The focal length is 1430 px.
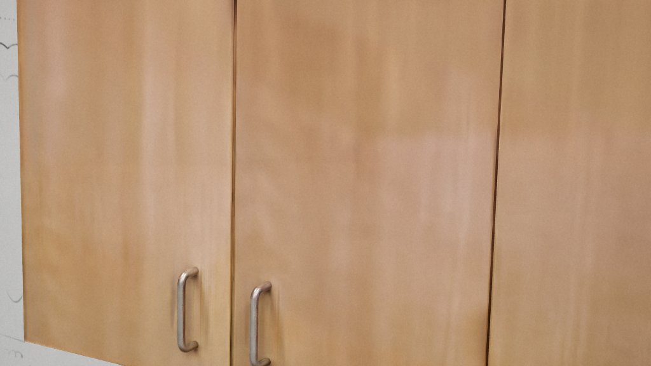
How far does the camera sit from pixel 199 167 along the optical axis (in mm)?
1746

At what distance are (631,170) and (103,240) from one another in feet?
2.359

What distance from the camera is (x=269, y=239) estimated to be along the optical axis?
5.618 feet

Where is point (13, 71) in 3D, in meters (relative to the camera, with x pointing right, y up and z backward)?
(-0.544, 0.195, -2.489)

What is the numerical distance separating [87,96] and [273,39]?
297mm

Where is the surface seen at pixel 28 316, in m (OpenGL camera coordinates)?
(-0.404, -0.182, -1.941)

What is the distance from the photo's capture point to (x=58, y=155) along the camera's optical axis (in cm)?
186.3

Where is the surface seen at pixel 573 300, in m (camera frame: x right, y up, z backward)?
(0.265, -0.125, -1.521)

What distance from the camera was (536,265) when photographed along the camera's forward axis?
1537 mm

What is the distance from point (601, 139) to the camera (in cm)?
147.4

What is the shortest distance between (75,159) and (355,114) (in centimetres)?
42.8

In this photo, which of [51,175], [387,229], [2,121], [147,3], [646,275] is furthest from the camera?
[2,121]

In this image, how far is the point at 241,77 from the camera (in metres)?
1.693

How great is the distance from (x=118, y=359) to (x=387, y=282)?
430 mm

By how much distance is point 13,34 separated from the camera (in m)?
2.474

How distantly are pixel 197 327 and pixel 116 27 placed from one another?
1.278ft

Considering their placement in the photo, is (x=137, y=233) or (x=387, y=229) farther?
(x=137, y=233)

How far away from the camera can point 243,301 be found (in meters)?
1.749

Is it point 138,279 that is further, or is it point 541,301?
point 138,279

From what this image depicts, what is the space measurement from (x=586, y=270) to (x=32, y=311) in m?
0.802

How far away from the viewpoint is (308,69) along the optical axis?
164.3 centimetres

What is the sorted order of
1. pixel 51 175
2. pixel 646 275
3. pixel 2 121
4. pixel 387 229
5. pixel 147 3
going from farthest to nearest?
pixel 2 121 > pixel 51 175 > pixel 147 3 > pixel 387 229 > pixel 646 275
